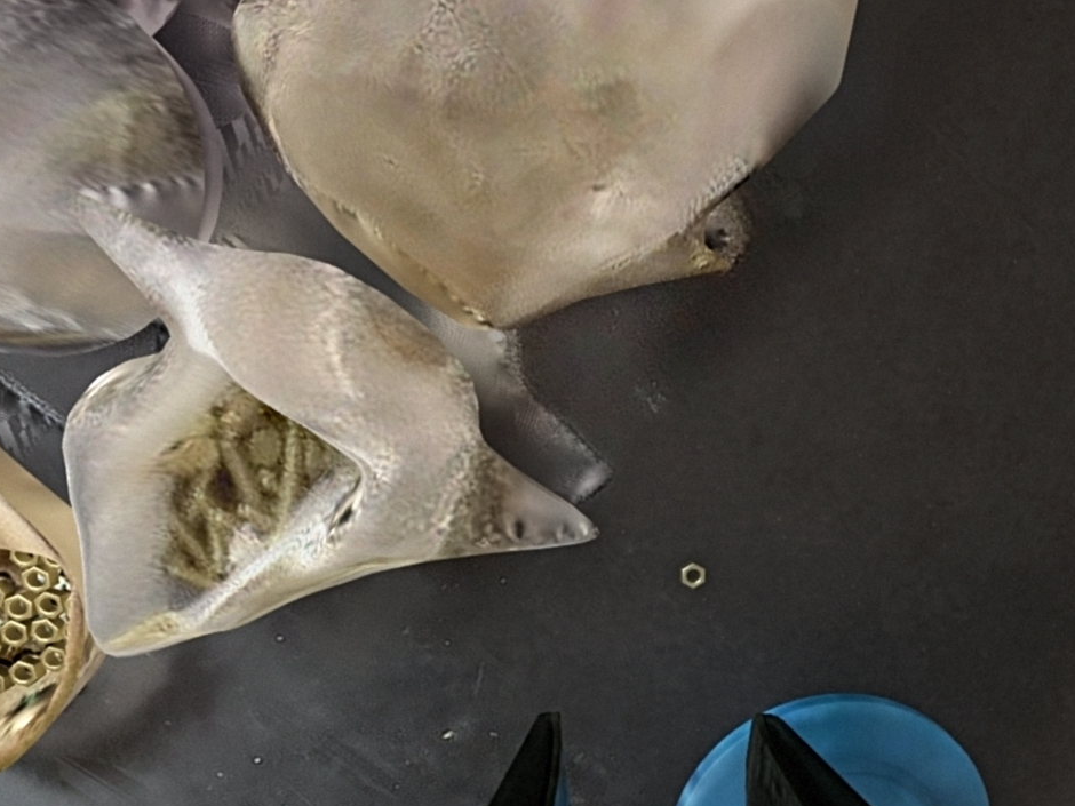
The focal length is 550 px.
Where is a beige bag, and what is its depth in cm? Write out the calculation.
Pixel: (603, 76)
Edges: (231, 28), (851, 28)
Span in pixels = 851 − 231 = 620 px
Actual span ≈ 14.9 cm
Depth = focal length × actual span / span in pixels = 550 × 14.9 / 620 = 13.2 cm
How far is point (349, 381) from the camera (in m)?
0.119
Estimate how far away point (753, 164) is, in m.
0.143
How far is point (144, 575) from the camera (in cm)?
13.6
